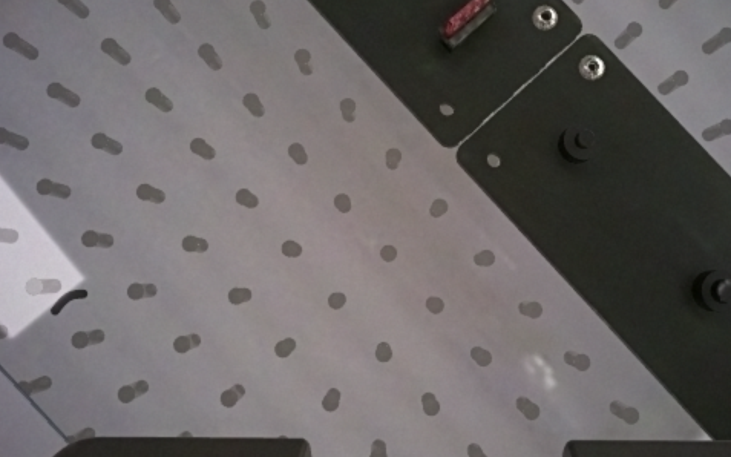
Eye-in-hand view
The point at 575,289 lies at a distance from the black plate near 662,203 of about 4.4cm.
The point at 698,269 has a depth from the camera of 23.8cm.
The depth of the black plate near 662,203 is 24.0cm.
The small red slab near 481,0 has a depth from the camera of 22.9cm.
